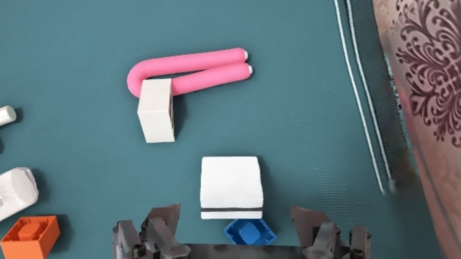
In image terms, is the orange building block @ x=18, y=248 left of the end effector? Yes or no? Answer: Yes.
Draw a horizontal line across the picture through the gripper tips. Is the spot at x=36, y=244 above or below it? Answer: Below.
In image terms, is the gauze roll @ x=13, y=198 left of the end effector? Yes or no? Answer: Yes.
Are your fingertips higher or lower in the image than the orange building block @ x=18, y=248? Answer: Higher.
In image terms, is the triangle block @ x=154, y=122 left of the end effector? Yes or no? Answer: Yes.
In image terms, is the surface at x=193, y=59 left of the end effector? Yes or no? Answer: Yes.
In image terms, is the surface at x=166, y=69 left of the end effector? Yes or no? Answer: Yes.
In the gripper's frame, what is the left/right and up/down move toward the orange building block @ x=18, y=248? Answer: 174 mm left / 47 mm down.
